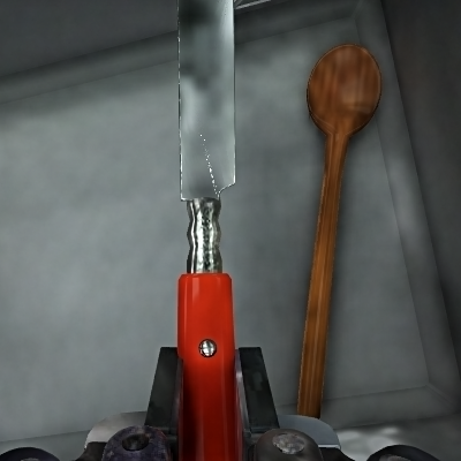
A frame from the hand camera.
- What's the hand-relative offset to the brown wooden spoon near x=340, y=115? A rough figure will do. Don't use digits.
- Eight centimetres right; seven centimetres up; nineteen centimetres forward
